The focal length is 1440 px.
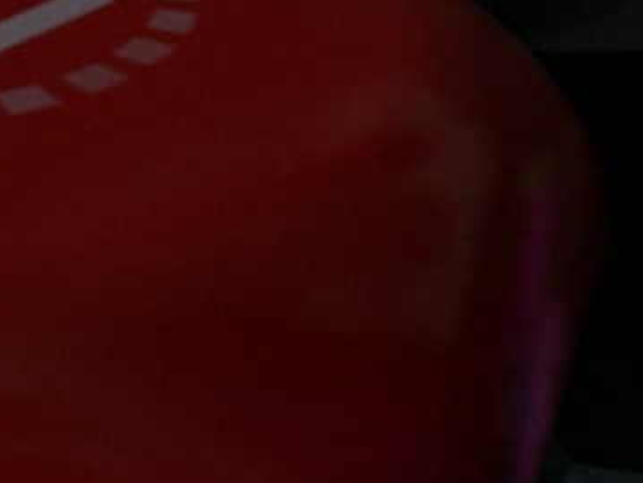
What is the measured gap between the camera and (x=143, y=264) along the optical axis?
1.44 inches

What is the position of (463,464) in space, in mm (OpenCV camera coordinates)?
(4, 6, 39)

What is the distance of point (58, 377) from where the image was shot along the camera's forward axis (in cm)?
3.4

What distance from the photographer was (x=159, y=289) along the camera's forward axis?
3.6 cm

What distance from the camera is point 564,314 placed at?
46 millimetres

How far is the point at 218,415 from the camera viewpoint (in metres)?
0.035

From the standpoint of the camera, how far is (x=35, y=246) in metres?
0.036

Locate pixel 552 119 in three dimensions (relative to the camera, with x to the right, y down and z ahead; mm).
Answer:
(8, -4, 51)

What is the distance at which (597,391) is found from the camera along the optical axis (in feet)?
0.696

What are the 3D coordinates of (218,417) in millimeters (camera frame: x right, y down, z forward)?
(-2, 4, 35)

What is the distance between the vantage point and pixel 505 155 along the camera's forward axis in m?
0.046

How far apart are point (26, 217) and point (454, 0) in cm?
2.3

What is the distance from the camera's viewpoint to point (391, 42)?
1.91 inches
